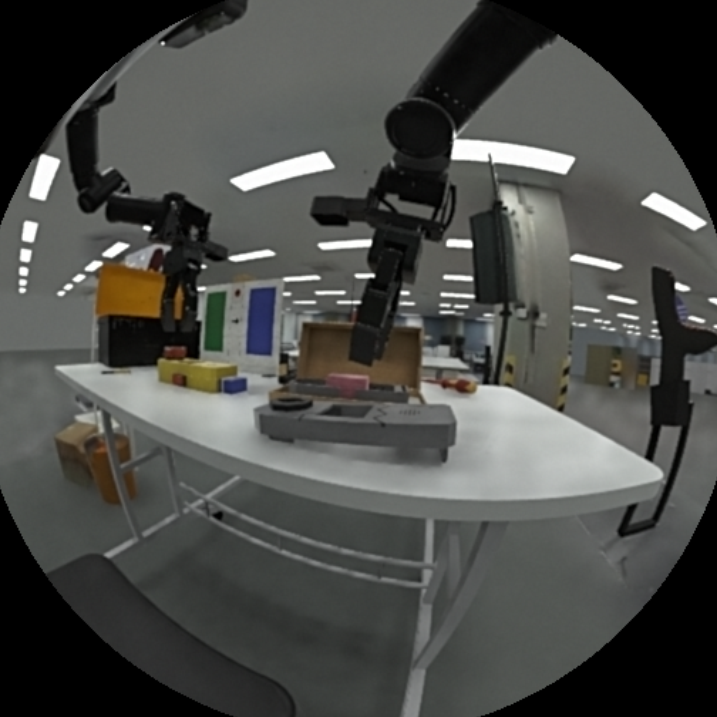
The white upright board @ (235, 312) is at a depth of 0.672 m.
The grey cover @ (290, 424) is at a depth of 0.217 m.
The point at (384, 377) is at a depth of 0.514 m.
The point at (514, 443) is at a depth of 0.240 m.
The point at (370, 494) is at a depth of 0.159 m.
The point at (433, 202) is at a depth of 0.291 m.
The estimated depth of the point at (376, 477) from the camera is 0.178 m.
